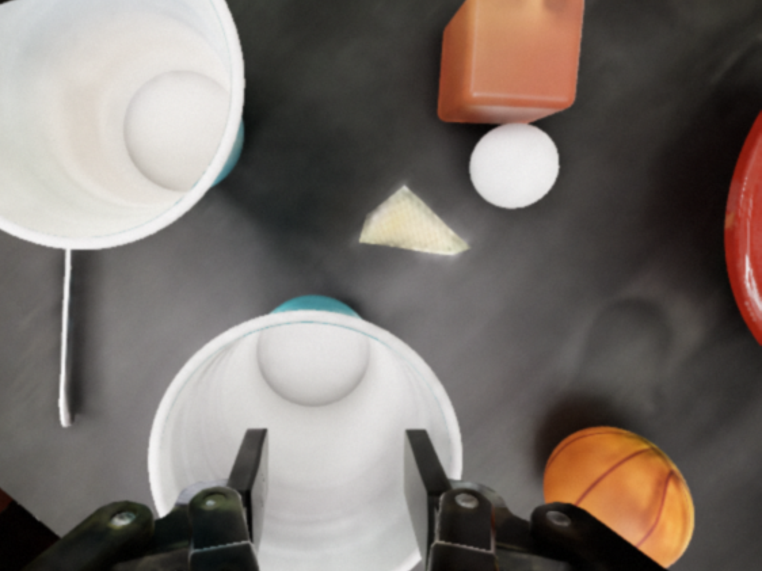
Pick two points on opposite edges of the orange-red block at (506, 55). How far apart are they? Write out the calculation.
Actual span ≈ 6.1 cm
Edges: (442, 52), (578, 59)
Apparent span = √((578 - 442)² + (59 - 52)²) = 136 px
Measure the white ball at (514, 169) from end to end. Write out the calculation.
Actual span ≈ 3.8 cm
Edges: (514, 123), (514, 207)
Apparent span = 207 - 123 = 84 px
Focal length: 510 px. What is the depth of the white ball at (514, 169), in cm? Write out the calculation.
Distance from the camera = focal length · actual span / apparent span = 510 · 3.8 / 84 = 23.1 cm
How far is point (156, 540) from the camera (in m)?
0.11
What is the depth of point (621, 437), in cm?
24.2
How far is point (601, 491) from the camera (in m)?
0.23
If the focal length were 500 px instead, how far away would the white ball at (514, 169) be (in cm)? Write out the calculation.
Distance from the camera = focal length · actual span / apparent span = 500 · 3.8 / 84 = 22.6 cm
